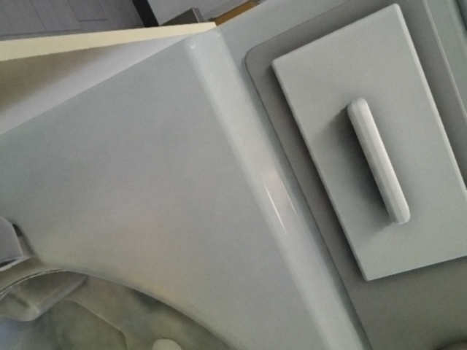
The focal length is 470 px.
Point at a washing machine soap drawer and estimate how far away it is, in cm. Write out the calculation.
Position in the image: (402, 195)
Opposite edges: (333, 32), (434, 263)
Size in the image = sqrt((434 - 333)^2 + (263 - 32)^2) = 252 px
True size: about 10.0 cm
Distance = focal length * true size / size in the image = 470 * 10.0 / 252 = 18.7 cm
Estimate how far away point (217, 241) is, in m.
0.201
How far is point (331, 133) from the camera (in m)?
0.184
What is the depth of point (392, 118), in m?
0.176
